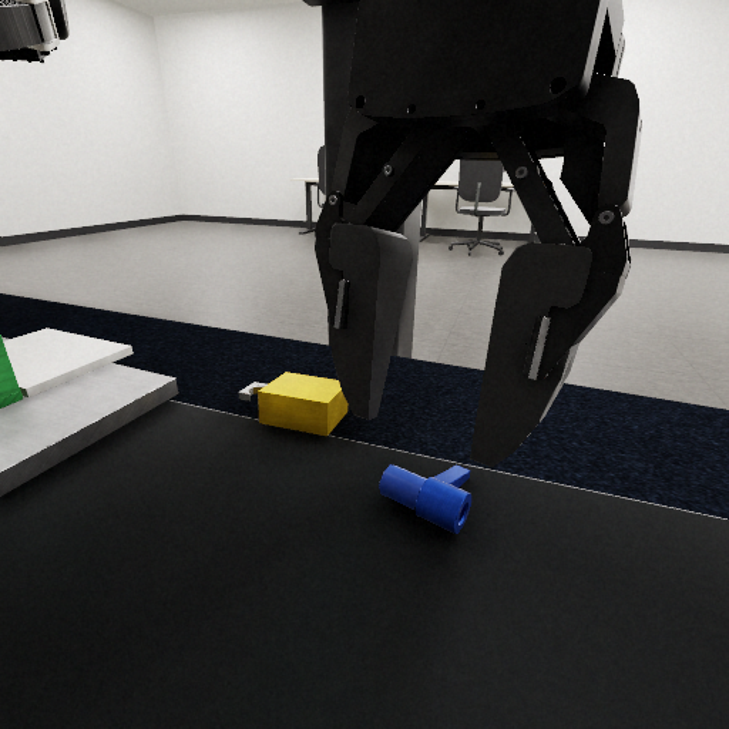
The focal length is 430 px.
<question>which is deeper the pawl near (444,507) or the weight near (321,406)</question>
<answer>the weight</answer>
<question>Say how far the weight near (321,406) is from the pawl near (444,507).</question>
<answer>about 9.3 cm</answer>
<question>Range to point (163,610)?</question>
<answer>about 15.1 cm</answer>
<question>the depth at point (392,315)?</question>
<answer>about 19.4 cm</answer>
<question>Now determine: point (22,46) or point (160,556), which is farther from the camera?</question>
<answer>point (22,46)</answer>
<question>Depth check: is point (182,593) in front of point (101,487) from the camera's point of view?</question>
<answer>yep</answer>
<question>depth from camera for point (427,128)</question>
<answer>about 15.7 cm</answer>
